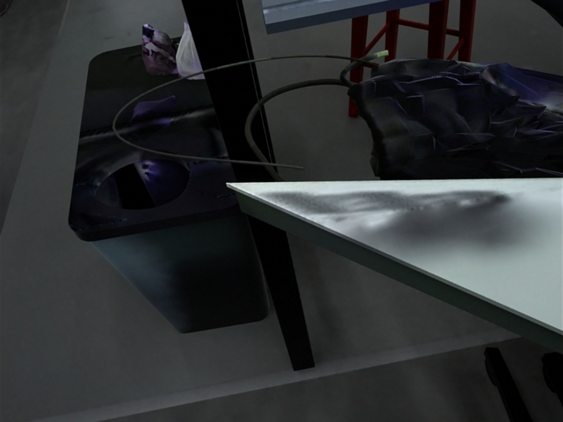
The flat panel located at (x=405, y=238) vs the stool located at (x=441, y=7), which is nearer the lens? Tell me briefly.
Answer: The flat panel, by the look of it.
Point (x=460, y=310) vs point (x=268, y=7), which is nearer the lens? Tell me briefly.
Answer: Point (x=268, y=7), by the look of it.
Point (x=562, y=321) vs point (x=201, y=369), which is nearer the lens? Tell me briefly.
Answer: Point (x=562, y=321), by the look of it.
Point (x=53, y=356) vs point (x=421, y=104), which is nearer the lens? Tell me briefly.
Answer: Point (x=421, y=104), by the look of it.
What's the distance from my viewpoint to point (x=123, y=98)? Answer in a sentence.
Answer: It's about 106.4 centimeters away.
Calculate the distance from the flat panel located at (x=405, y=238) to the stool located at (x=441, y=7). Tell me briefly.
Answer: Around 119.2 centimeters, point to point.
How far would I have to move to get from point (x=460, y=310) to point (x=562, y=321) in a straight line? Tell me briefly.
Answer: ~107.4 centimeters
